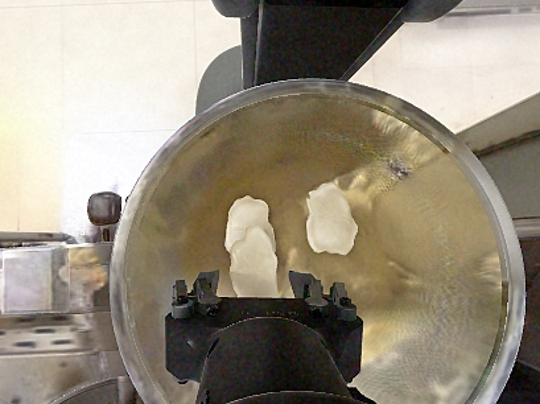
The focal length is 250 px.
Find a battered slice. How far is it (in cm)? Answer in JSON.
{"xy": [260, 283], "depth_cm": 24.3}
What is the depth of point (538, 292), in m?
0.32
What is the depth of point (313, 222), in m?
0.26
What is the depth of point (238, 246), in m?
0.24
